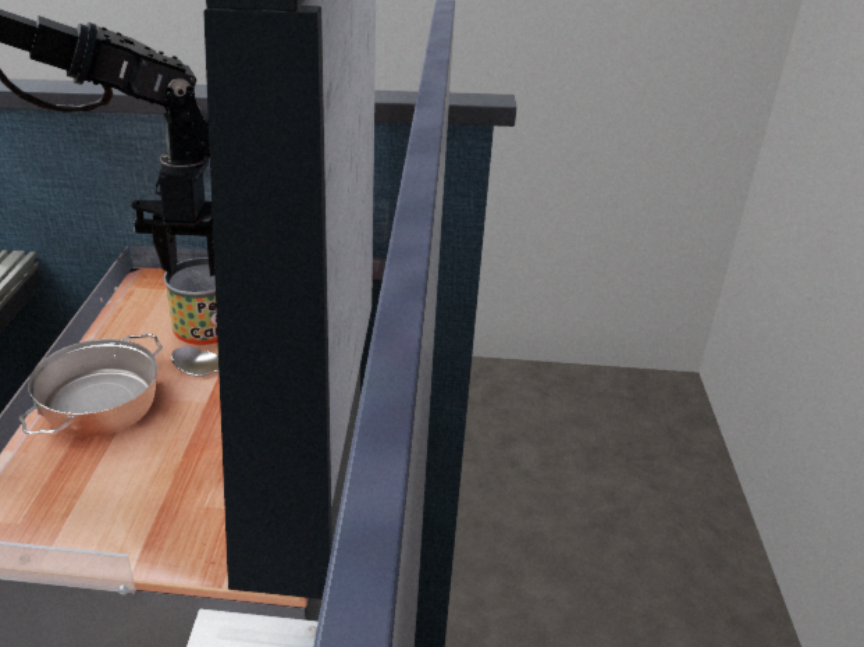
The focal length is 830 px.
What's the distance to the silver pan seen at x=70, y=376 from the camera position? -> 29.9 inches
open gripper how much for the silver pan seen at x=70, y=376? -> 4.2 inches
